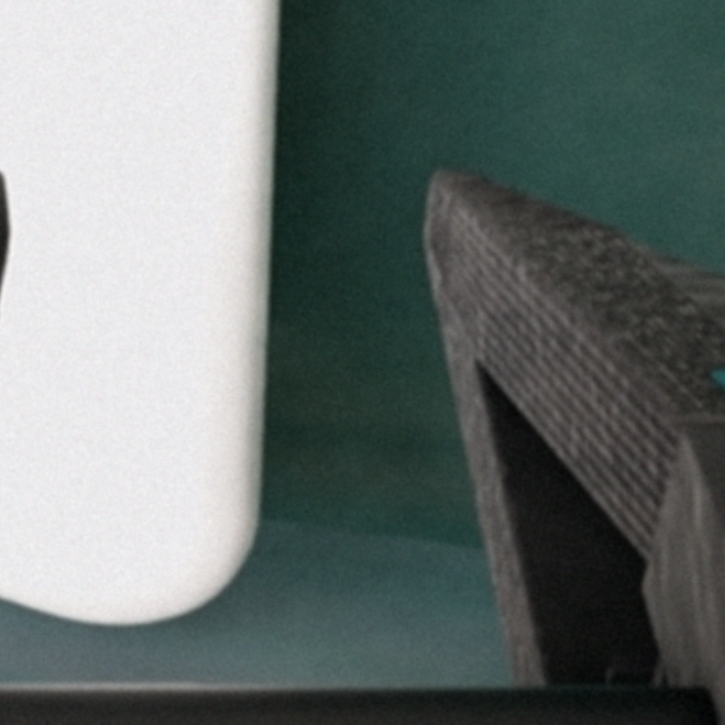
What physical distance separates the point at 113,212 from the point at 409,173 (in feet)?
0.16

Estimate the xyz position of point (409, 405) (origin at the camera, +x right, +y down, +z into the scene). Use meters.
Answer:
(0.007, 0.007, 0.266)

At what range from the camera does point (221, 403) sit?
0.710 ft

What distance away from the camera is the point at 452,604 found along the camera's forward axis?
272 millimetres

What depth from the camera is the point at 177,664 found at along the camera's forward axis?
0.27m

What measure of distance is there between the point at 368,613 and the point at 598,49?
0.10 m

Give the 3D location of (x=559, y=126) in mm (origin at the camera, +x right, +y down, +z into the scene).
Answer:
(27, -33, 226)

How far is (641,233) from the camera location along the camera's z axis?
23.3cm

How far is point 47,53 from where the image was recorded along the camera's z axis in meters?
0.24

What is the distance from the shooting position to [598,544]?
13.9 centimetres

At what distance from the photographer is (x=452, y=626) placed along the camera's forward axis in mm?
268

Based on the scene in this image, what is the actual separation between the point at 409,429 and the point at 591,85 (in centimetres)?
7.2

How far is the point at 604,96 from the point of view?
0.22 metres

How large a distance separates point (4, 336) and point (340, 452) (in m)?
0.06

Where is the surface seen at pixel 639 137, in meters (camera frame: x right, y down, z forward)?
(0.037, -0.031, 0.224)

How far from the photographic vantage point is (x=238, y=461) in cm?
22.3
